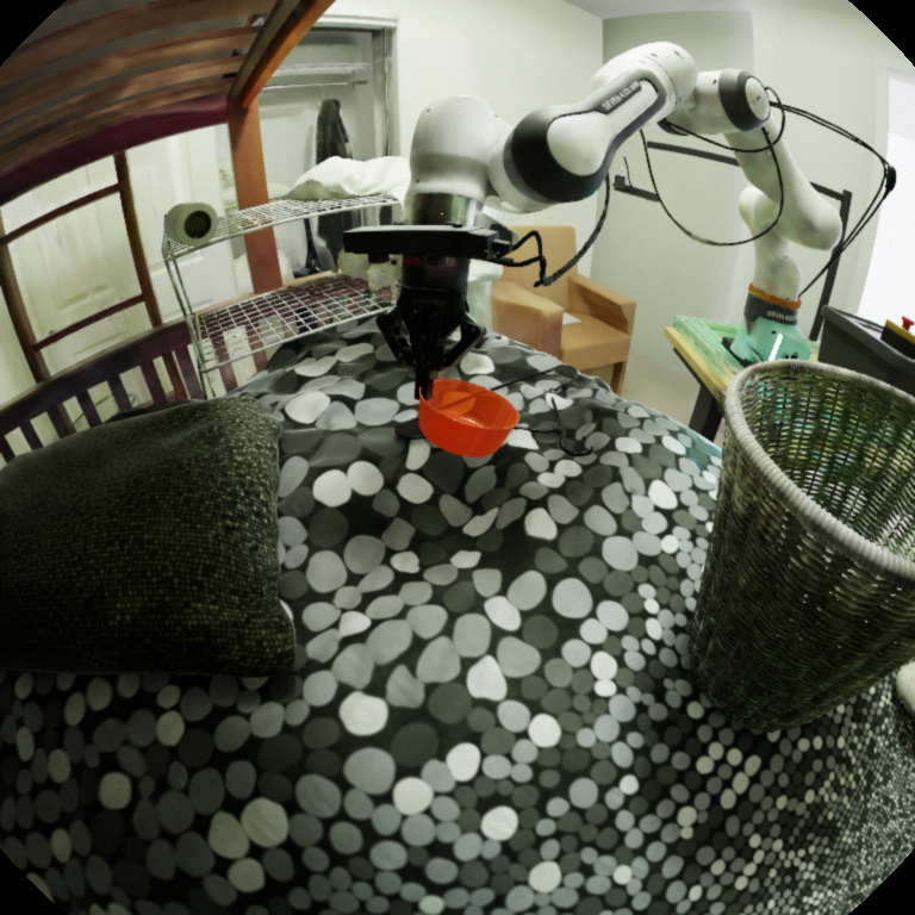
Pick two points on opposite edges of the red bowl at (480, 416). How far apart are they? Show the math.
True size ~ 10.3 cm
Opposite edges: (419, 400), (507, 435)
Size in pixels = sqrt((507 - 419)**2 + (435 - 400)**2) = 95 px
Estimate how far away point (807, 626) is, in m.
0.167
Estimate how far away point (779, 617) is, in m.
0.186
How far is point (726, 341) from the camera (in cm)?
81.0
